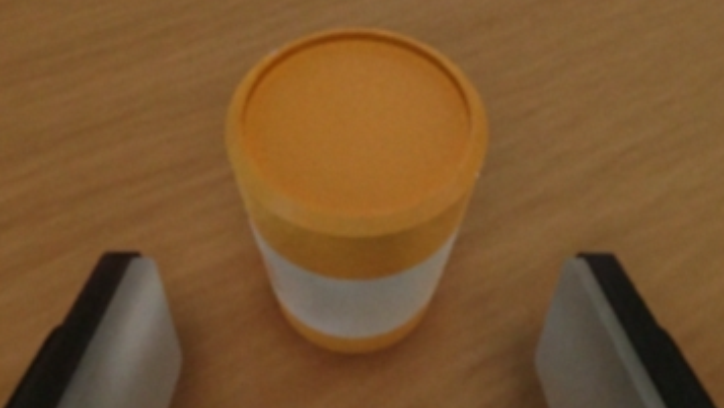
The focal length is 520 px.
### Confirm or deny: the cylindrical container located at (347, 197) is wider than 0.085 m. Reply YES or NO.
NO

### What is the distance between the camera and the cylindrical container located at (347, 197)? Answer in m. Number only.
0.08

